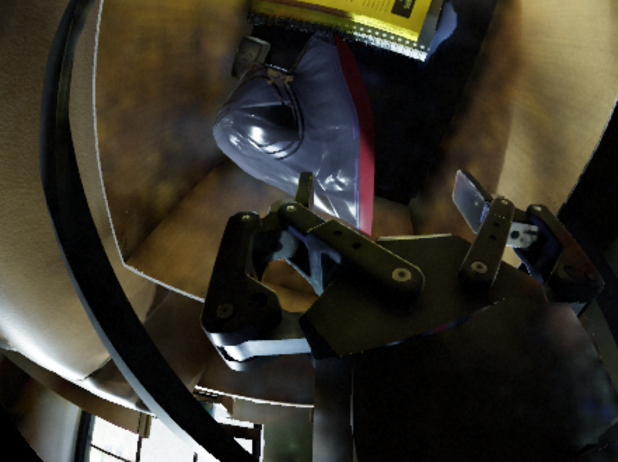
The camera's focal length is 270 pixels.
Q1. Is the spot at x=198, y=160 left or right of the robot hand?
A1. Left

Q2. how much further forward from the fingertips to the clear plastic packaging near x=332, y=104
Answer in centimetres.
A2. 14.2 centimetres

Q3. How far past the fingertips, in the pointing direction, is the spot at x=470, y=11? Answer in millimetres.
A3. 158 millimetres

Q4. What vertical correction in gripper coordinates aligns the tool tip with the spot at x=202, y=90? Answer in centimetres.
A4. Up 4.6 centimetres

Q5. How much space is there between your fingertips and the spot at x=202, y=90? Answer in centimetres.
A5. 22.3 centimetres

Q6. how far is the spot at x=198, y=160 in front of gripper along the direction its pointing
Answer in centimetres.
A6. 13.9 centimetres

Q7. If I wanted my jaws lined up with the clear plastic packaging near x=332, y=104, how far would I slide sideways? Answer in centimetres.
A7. Left 3.1 centimetres

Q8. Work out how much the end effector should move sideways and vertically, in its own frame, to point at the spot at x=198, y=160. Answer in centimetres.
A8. Left 20.0 centimetres; down 4.0 centimetres

